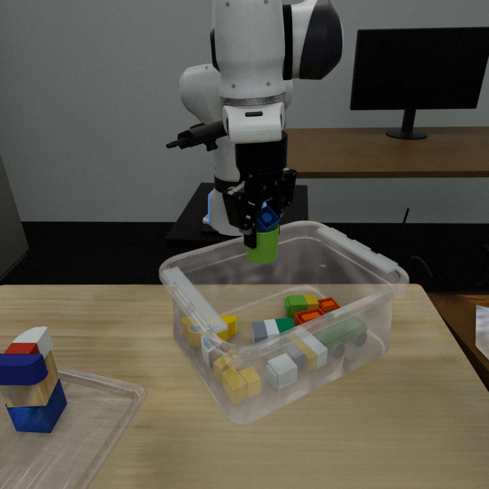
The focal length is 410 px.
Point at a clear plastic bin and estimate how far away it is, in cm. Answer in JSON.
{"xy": [256, 371], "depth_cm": 52.4}
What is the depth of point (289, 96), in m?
0.891
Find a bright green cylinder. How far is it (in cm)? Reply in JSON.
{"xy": [262, 255], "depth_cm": 64.9}
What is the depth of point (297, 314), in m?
0.712
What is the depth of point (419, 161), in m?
1.697
